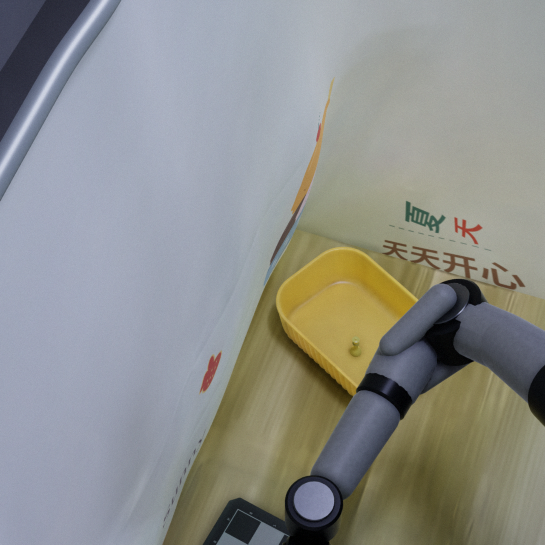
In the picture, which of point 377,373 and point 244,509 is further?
point 244,509

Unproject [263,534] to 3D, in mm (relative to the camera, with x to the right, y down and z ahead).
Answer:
(-12, 349, 1791)

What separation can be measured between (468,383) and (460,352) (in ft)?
1.352

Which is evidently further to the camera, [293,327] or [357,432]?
[293,327]

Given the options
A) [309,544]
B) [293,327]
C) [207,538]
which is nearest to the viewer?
[309,544]

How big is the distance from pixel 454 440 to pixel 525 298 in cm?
27.4

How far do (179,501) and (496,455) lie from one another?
0.447 meters

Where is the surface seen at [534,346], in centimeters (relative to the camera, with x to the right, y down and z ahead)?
(28.1, 8.0, 143.9)

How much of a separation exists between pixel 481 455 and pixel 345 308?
1.006ft

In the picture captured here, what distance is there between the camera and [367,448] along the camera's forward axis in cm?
150.7

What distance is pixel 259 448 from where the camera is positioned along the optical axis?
1.887 m

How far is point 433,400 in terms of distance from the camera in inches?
76.17

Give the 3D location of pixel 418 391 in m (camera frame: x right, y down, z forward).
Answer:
(0.170, 0.138, 1.557)

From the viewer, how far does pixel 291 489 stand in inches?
58.18

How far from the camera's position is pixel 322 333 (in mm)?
1997

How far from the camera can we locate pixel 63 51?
79.6 cm

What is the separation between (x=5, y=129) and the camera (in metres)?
3.204

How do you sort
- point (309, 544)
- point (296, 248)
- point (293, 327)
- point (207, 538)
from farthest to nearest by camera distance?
point (296, 248)
point (293, 327)
point (207, 538)
point (309, 544)

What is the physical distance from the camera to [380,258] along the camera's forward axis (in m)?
2.081

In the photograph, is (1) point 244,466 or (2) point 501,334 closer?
(2) point 501,334

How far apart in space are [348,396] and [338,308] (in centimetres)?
15.3

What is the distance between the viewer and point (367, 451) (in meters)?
1.507

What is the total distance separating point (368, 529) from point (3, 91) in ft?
6.016
